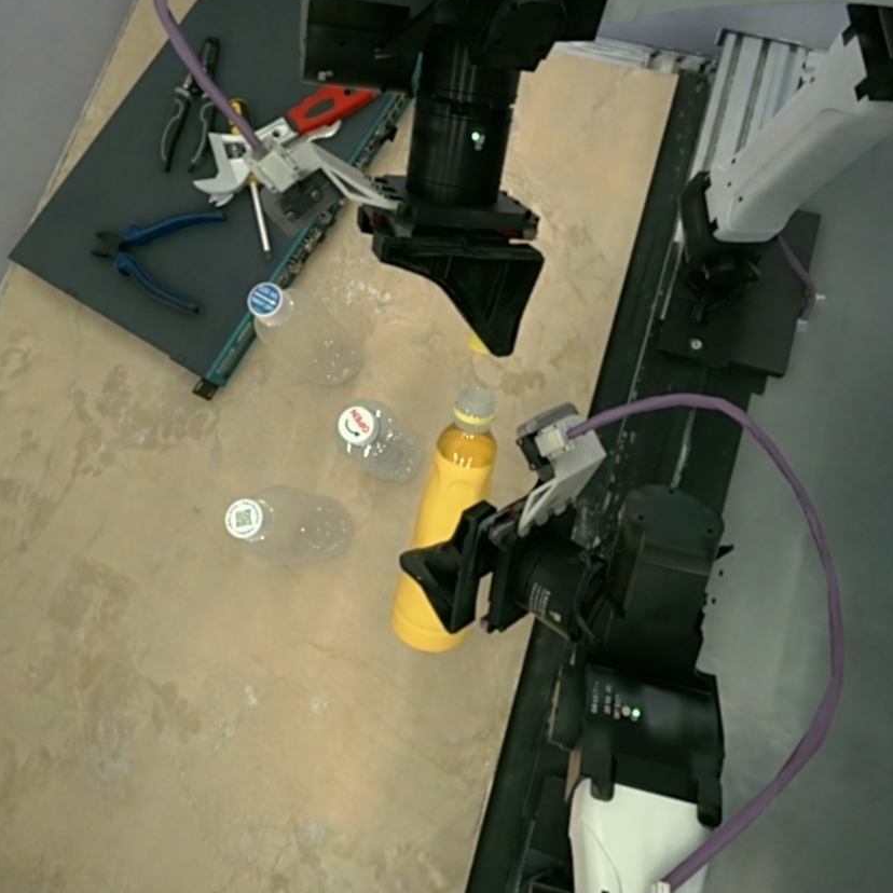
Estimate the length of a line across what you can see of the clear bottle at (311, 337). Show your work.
True size ≈ 5.9 cm
Edges: (289, 360), (333, 316)
Size in pixels = √((333 − 289)² + (360 − 316)²) = 62 px
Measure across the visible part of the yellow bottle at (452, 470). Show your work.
True size ≈ 4.6 cm
Edges: (431, 464), (491, 481)
Size in pixels = √((491 − 431)² + (481 − 464)²) = 62 px
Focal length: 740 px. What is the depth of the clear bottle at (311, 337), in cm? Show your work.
Distance = focal length × true size / size in pixels = 740 × 5.9 / 62 = 70.4 cm
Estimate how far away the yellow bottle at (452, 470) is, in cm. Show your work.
Distance = focal length × true size / size in pixels = 740 × 4.6 / 62 = 54.9 cm
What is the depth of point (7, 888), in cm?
70.9
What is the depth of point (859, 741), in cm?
65.9
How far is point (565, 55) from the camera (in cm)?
87.0
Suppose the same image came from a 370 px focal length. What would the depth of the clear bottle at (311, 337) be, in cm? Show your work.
Distance = focal length × true size / size in pixels = 370 × 5.9 / 62 = 35.2 cm
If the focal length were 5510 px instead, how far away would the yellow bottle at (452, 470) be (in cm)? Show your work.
Distance = focal length × true size / size in pixels = 5510 × 4.6 / 62 = 408.8 cm
